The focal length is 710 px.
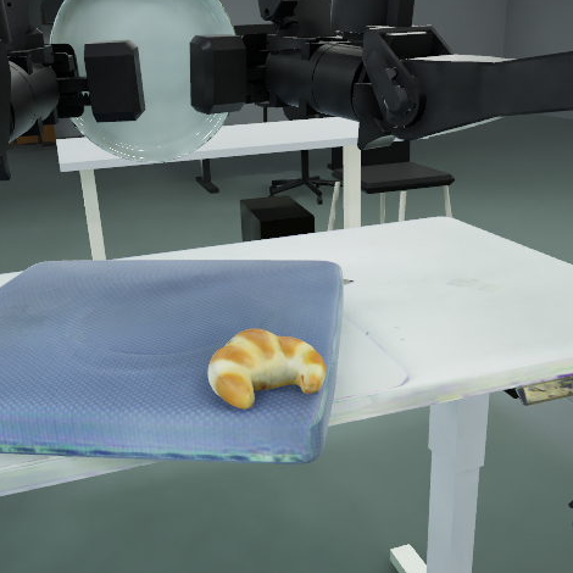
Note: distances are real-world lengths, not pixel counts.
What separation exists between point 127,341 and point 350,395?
0.739 feet

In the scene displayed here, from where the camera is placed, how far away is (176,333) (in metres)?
0.715

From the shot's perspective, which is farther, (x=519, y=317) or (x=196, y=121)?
(x=519, y=317)

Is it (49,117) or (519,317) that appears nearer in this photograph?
(49,117)

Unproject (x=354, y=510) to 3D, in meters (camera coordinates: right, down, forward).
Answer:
(0.172, 0.570, 1.794)

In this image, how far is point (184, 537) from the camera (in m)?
1.714

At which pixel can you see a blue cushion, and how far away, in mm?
(144, 365), 651 mm

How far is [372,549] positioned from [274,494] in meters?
0.325

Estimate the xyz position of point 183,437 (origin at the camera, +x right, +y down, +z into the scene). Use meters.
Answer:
(-0.085, 0.124, 0.581)

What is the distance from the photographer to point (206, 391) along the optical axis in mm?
604

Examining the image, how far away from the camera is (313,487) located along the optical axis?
6.216 feet

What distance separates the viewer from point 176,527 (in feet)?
5.745

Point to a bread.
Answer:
(265,351)

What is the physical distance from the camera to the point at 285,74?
619 millimetres

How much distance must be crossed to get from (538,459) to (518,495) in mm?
196

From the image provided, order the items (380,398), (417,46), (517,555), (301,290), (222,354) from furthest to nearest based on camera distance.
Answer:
(517,555)
(301,290)
(380,398)
(222,354)
(417,46)

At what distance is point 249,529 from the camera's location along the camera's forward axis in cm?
173.3

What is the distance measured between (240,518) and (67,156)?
1265 millimetres

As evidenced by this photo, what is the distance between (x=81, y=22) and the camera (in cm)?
67.6
